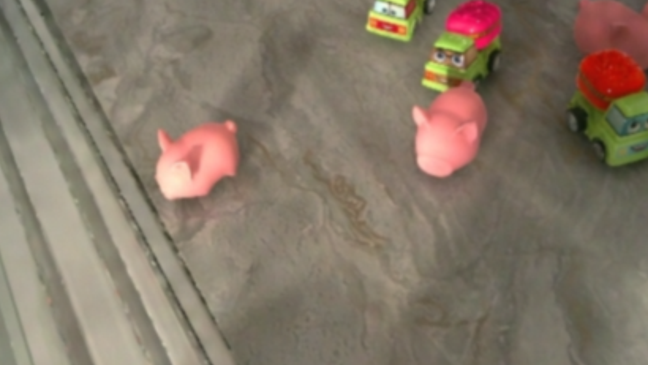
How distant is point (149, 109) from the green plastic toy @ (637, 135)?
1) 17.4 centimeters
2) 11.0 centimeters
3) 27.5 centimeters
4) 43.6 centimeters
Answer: 3
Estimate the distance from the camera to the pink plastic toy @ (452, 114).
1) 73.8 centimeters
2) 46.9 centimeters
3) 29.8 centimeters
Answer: 3
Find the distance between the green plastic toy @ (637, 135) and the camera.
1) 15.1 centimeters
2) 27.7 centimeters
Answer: 2
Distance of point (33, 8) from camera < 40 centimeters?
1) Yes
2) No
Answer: 2
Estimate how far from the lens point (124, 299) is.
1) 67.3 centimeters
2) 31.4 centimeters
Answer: 2
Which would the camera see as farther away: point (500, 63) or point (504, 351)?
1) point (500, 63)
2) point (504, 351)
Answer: 1
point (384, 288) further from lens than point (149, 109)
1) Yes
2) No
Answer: 2
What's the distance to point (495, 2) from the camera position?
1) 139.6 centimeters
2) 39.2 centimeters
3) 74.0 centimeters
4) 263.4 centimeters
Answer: 2
